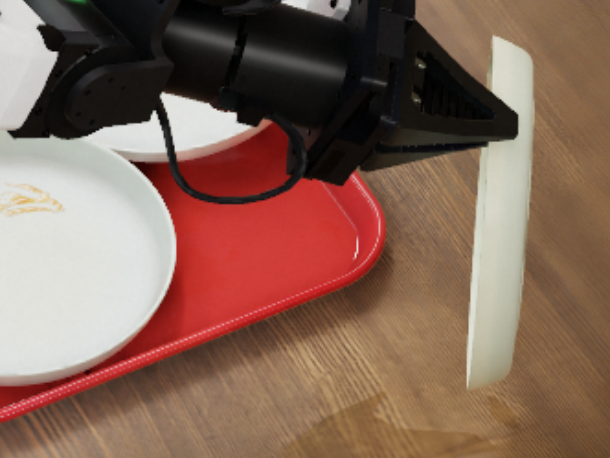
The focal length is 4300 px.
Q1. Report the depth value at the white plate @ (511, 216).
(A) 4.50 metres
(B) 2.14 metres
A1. B

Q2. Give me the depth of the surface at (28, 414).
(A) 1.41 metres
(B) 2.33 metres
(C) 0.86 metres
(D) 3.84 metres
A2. B

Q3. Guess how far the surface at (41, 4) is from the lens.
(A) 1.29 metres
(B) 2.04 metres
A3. B

